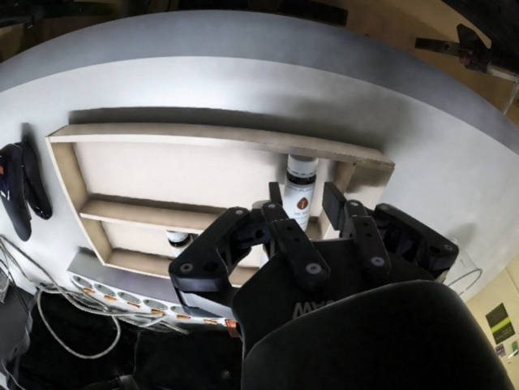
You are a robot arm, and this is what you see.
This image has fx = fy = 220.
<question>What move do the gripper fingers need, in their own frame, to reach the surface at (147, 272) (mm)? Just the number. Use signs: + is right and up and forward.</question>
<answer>(-166, -112, 18)</answer>
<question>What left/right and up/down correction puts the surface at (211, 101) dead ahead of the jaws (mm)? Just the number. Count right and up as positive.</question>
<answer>(-66, 70)</answer>
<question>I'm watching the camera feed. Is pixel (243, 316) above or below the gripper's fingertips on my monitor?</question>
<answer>below</answer>
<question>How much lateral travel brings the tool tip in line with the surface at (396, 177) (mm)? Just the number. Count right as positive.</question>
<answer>102</answer>
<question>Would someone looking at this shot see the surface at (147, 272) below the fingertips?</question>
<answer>yes</answer>
